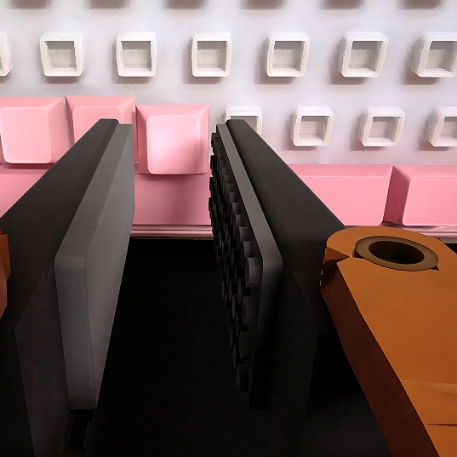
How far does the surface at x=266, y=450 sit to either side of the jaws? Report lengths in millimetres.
59 millimeters to the right.
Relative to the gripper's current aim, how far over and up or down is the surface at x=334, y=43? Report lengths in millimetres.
41 millimeters to the right, then 24 millimeters up.
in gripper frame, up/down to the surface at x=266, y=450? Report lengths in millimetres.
215 millimeters down.
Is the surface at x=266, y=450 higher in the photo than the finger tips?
No.
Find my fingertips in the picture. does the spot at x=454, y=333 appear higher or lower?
Lower.
